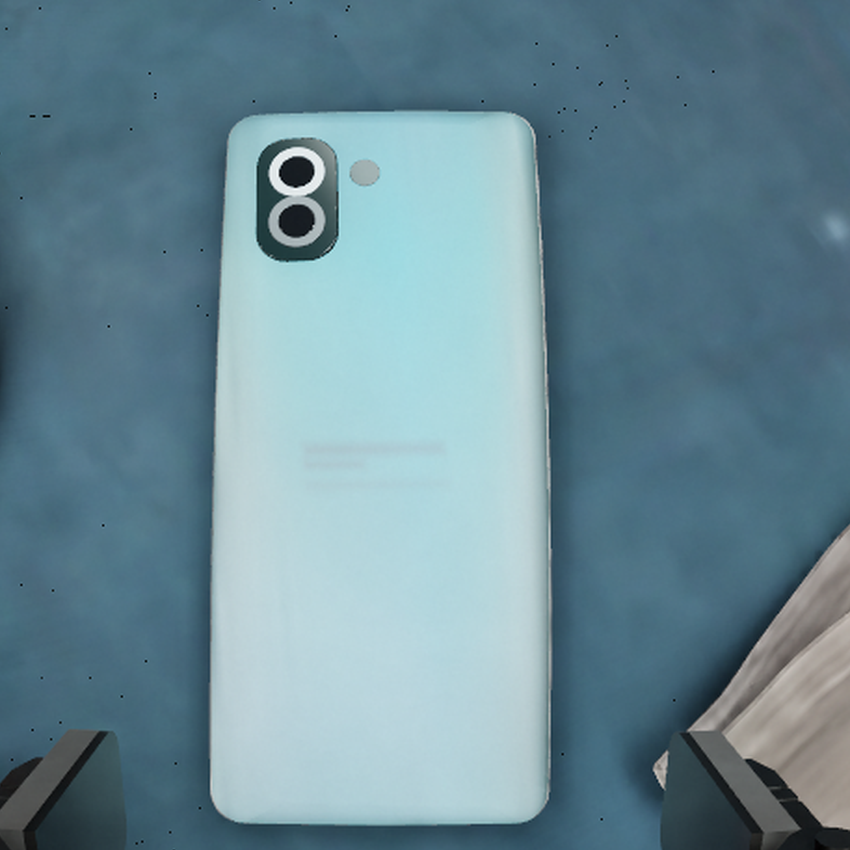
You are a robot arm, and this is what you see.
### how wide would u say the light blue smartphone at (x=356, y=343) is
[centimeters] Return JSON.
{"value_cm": 7.1}

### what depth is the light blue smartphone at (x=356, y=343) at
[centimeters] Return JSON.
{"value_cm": 20.7}

